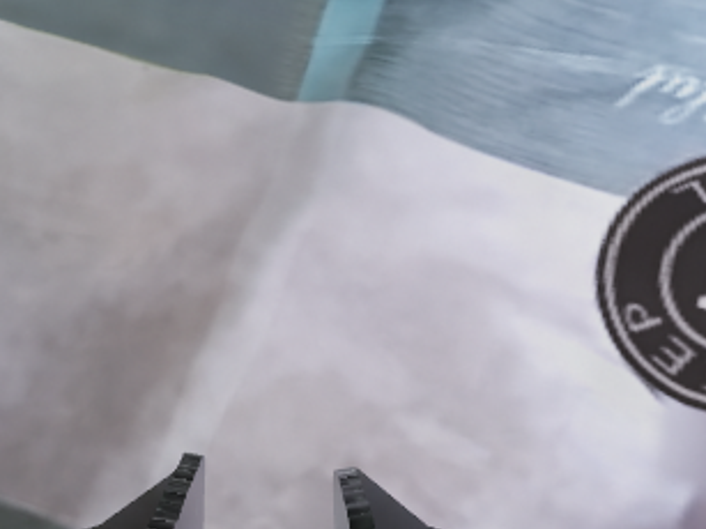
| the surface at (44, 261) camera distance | 0.200 metres |
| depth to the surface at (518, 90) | 0.230 metres |
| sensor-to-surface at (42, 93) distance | 0.215 metres |
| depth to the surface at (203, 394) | 0.185 metres |
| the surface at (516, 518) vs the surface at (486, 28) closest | The surface at (516, 518) |
